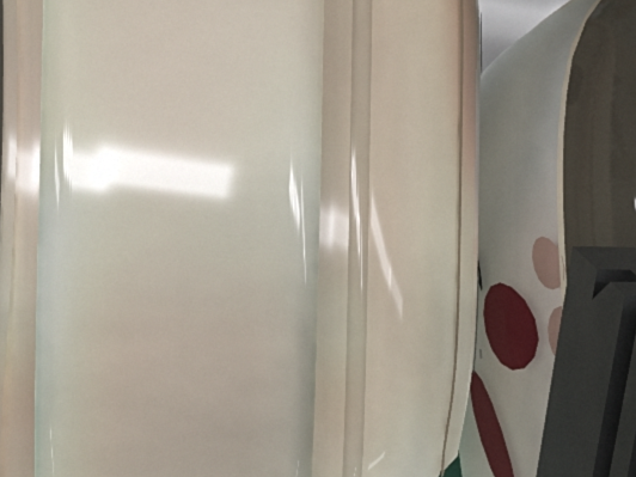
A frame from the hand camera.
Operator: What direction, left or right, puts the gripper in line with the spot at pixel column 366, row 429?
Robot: Right
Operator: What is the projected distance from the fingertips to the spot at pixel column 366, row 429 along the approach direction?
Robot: 3.7 centimeters
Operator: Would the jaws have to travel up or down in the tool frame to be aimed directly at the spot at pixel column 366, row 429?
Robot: Down
